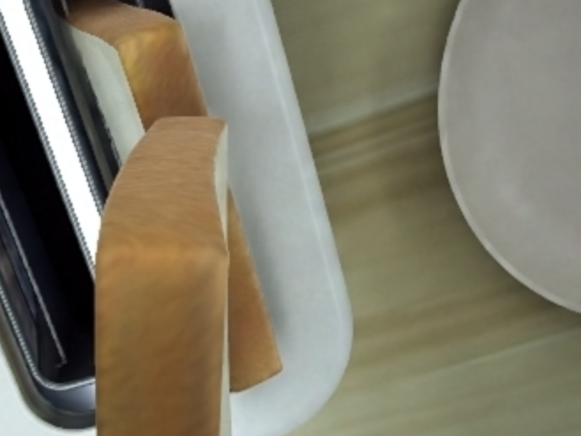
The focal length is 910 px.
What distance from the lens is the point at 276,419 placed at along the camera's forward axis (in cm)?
29.6

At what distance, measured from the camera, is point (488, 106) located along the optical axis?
1.391ft

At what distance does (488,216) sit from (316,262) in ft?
0.555

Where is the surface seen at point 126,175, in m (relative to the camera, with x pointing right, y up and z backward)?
(-0.027, 0.007, -0.150)

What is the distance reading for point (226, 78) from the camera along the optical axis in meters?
0.264

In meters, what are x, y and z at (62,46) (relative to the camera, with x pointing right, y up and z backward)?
(-0.071, 0.053, -0.281)

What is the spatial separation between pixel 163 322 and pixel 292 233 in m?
0.164

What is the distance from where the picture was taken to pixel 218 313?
0.116m

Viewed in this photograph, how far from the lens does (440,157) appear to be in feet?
1.432

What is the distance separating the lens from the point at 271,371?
10.71 inches

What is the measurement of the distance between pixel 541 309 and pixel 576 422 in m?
0.068

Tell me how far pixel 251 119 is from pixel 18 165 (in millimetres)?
121

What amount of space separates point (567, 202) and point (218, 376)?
1.153 feet

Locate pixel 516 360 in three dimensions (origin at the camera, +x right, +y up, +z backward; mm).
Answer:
(113, -73, -469)

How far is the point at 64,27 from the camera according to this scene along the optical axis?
29.0cm

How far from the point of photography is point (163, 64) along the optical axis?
0.229m

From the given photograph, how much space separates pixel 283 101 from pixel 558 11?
197 mm

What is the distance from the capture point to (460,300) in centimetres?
45.8
